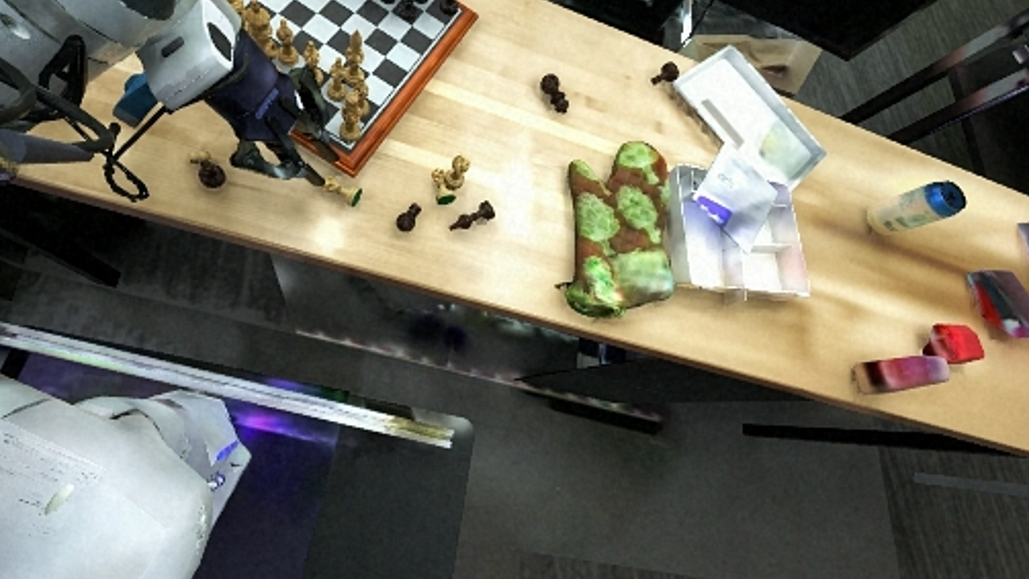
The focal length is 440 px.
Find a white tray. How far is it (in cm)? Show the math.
Position in the image: (727, 99)
Endpoints: (700, 63), (803, 178)
Size in the image = √((803 - 700)² + (178 - 63)²) = 154 px
True size ≈ 29.0 cm
Distance = focal length · true size / size in the image = 440 · 29.0 / 154 = 82.9 cm
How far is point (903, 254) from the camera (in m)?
0.858
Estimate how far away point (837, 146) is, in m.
0.906
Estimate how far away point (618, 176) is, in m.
0.704
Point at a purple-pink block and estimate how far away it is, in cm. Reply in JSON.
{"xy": [890, 379], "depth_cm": 68.5}
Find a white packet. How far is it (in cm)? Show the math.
Position in the image: (723, 189)
Endpoints: (709, 169), (762, 223)
Size in the image = √((762 - 709)² + (223 - 169)²) = 76 px
True size ≈ 12.4 cm
Distance = focal length · true size / size in the image = 440 · 12.4 / 76 = 71.8 cm
